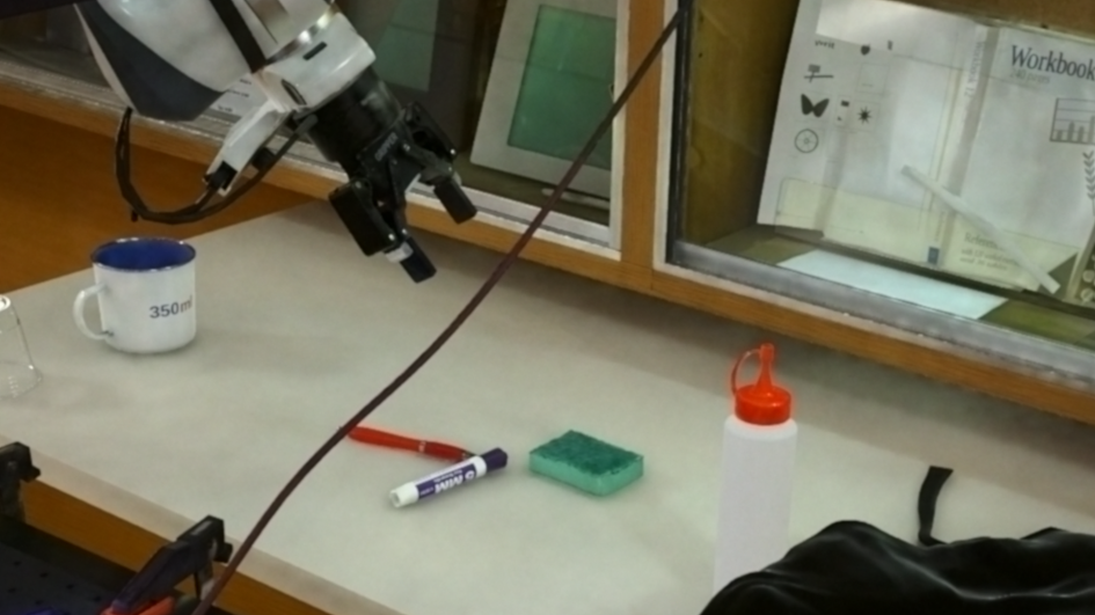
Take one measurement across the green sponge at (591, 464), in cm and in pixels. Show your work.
Actual size ≈ 8.9 cm
Endpoints: (539, 445), (634, 481)
Apparent size = √((634 - 539)² + (481 - 445)²) = 102 px
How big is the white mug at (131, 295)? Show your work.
Actual size ≈ 10.9 cm
Endpoints: (77, 295), (194, 295)
Apparent size = 194 - 77 = 117 px
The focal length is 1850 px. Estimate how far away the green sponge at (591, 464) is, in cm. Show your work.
Depth = focal length · actual size / apparent size = 1850 · 8.9 / 102 = 161.4 cm
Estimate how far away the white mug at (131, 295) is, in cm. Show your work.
Depth = focal length · actual size / apparent size = 1850 · 10.9 / 117 = 172.4 cm
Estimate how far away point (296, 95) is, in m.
1.406
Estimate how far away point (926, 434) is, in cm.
170.0
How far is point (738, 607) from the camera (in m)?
1.245
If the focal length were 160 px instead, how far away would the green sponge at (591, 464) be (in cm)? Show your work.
Depth = focal length · actual size / apparent size = 160 · 8.9 / 102 = 14.0 cm
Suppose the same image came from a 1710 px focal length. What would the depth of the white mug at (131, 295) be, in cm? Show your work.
Depth = focal length · actual size / apparent size = 1710 · 10.9 / 117 = 159.3 cm
